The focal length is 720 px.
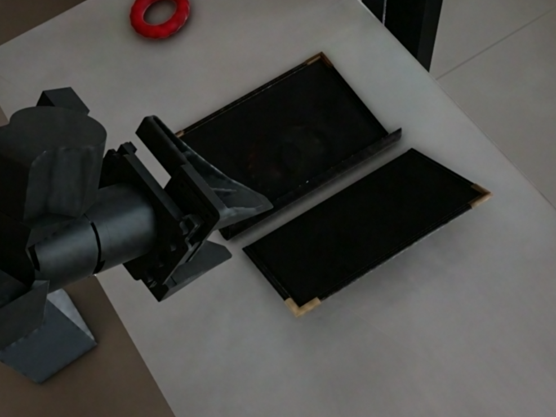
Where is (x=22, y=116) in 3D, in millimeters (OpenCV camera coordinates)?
(-154, -55, 433)

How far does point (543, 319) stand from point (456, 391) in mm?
116

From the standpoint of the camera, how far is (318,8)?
2.984 ft

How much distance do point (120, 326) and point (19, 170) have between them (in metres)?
1.165

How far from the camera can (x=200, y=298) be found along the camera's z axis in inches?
29.55

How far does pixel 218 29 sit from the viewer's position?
0.907 metres

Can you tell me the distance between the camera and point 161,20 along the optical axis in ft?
3.017

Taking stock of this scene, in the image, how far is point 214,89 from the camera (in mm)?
866

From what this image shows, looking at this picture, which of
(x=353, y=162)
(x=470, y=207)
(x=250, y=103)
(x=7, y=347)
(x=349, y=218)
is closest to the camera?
(x=470, y=207)

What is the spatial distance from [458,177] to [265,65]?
0.287 meters

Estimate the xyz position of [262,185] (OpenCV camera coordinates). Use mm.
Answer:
(-17, -25, 799)

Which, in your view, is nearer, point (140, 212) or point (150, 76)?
point (140, 212)

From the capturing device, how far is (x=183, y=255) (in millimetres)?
525

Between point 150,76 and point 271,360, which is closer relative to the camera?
point 271,360

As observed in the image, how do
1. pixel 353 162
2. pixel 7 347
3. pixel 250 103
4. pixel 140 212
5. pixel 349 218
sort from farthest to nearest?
pixel 7 347 > pixel 250 103 > pixel 353 162 > pixel 349 218 > pixel 140 212

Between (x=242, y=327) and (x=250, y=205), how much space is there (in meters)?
0.207

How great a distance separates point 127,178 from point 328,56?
1.371 ft

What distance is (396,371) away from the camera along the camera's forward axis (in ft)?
2.307

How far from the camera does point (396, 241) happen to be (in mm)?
682

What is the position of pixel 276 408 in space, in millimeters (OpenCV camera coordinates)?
(-2, 194, 696)

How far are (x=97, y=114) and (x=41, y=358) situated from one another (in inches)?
28.19

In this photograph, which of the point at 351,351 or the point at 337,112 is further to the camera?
the point at 337,112

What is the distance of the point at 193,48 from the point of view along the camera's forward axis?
89.6 cm
